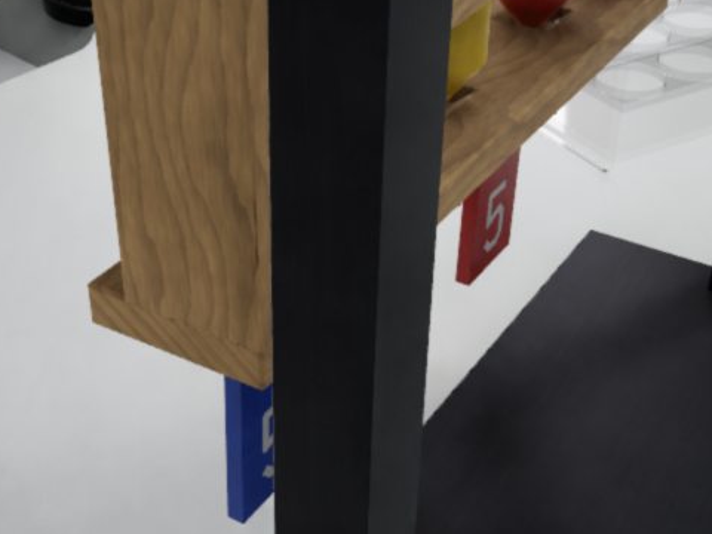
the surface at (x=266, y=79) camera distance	20 centimeters
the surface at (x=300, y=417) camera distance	17 centimeters
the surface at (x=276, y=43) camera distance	14 centimeters
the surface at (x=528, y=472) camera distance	37 centimeters
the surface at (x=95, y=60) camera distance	64 centimeters
